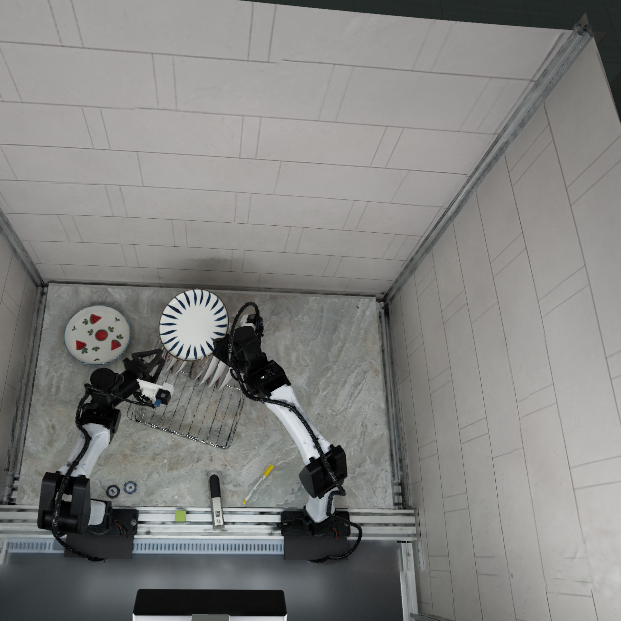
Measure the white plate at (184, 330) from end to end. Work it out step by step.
Real span ≈ 20.3 cm
Opposite edges: (171, 354), (214, 294)
Span in the image = sqrt((214 - 171)^2 + (354 - 294)^2) = 74 px
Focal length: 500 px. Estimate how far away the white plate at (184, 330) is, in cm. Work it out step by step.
Depth = focal length * real span / span in the image = 500 * 20.3 / 74 = 137.2 cm
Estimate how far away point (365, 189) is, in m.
1.267
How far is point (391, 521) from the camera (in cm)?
150.1
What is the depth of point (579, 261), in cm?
89.0
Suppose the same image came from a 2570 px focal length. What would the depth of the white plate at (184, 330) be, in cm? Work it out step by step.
Depth = focal length * real span / span in the image = 2570 * 20.3 / 74 = 705.0 cm
